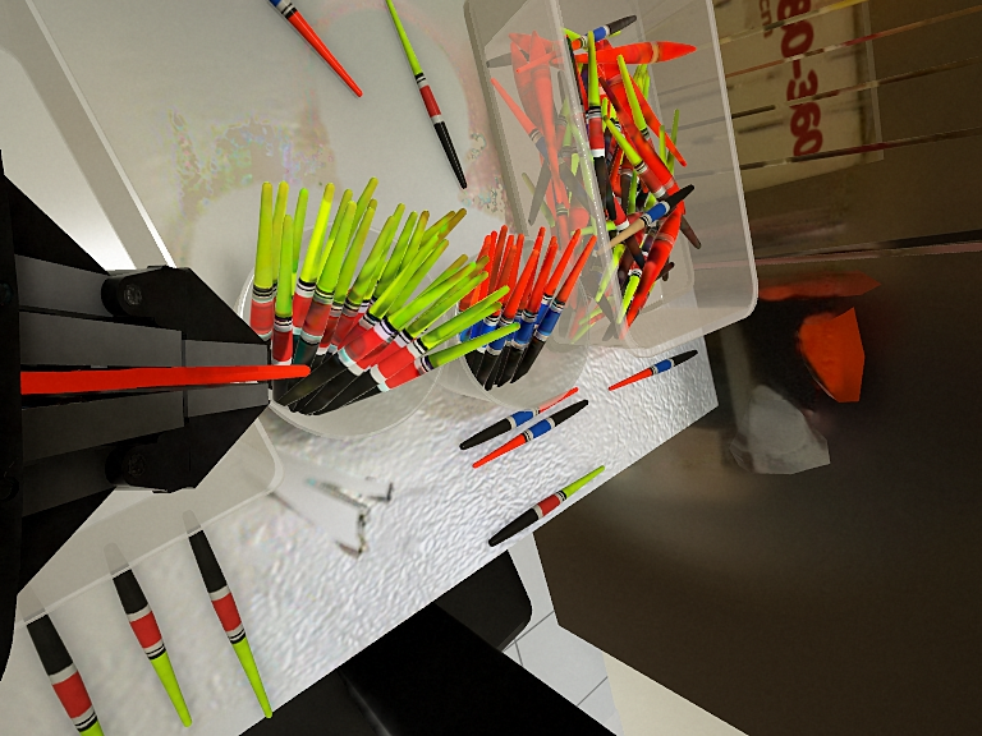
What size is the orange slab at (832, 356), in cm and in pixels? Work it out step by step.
Physical size: about 9.7 cm
Edge pixels: (825, 322), (843, 402)
Apparent size = sqrt((843 - 825)^2 + (402 - 322)^2) = 82 px
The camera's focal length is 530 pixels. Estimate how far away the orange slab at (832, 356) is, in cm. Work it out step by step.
Depth = focal length * physical size / apparent size = 530 * 9.7 / 82 = 62.7 cm
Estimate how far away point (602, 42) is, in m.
0.40
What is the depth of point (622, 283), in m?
0.39
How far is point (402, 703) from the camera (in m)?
0.62
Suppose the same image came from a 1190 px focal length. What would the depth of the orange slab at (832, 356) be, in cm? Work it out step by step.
Depth = focal length * physical size / apparent size = 1190 * 9.7 / 82 = 140.8 cm
